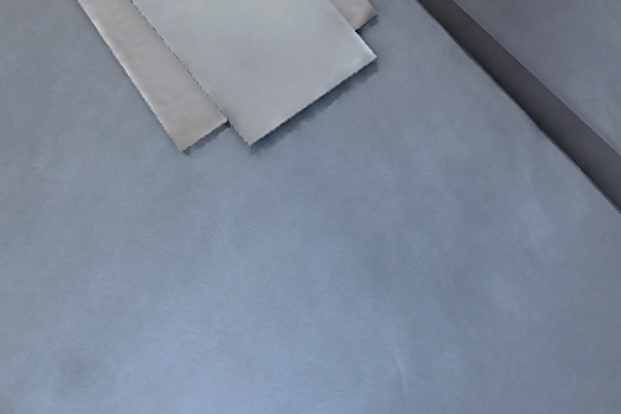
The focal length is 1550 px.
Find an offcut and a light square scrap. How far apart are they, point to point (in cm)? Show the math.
Offcut: pixel (256, 61), depth: about 136.2 cm
Light square scrap: pixel (157, 79), depth: about 134.8 cm
Gap across the image: about 8.6 cm
Depth gap = 136.2 - 134.8 = 1.4 cm
Total distance = sqrt(gap across the image^2 + depth gap^2) = sqrt(8.6^2 + 1.4^2) = 8.7 cm
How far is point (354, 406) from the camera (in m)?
1.269
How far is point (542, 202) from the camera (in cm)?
135.8
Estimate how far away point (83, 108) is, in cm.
133.3
